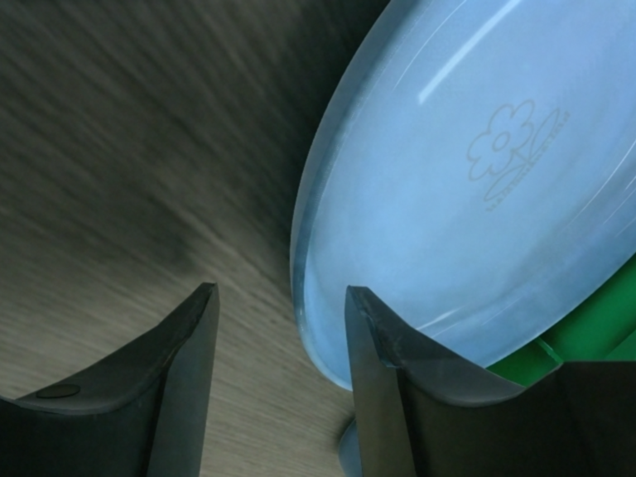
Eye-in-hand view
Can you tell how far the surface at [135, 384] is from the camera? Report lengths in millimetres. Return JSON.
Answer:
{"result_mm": 77}
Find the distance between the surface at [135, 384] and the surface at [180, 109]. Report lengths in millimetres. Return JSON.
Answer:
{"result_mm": 68}
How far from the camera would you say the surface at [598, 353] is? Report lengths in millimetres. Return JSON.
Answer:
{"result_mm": 246}
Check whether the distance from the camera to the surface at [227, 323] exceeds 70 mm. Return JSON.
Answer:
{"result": true}
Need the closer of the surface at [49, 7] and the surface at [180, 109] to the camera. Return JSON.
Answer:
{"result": "surface at [49, 7]"}
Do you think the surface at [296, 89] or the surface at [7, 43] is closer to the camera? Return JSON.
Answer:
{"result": "surface at [7, 43]"}
